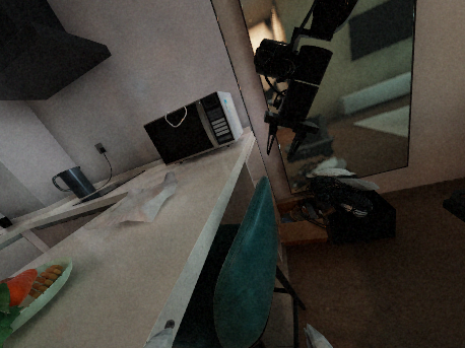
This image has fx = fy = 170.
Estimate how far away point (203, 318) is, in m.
0.412
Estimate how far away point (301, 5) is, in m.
0.921
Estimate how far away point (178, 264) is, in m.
0.261
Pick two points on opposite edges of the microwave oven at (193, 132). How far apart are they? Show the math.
Physical span ≈ 54.7 cm
Edge pixels: (156, 150), (236, 112)
Apparent span = √((236 - 156)² + (150 - 112)²) = 89 px
